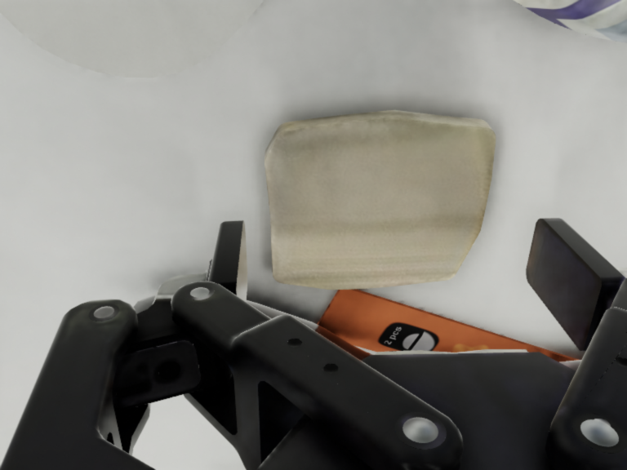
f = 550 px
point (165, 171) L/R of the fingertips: left
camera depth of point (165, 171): 17.3 centimetres
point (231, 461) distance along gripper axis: 3.3 centimetres
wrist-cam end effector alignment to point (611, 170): right by 7.9 centimetres and up by 1.3 centimetres
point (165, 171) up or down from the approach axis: up
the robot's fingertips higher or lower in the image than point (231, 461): higher
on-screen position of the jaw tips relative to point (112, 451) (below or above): above
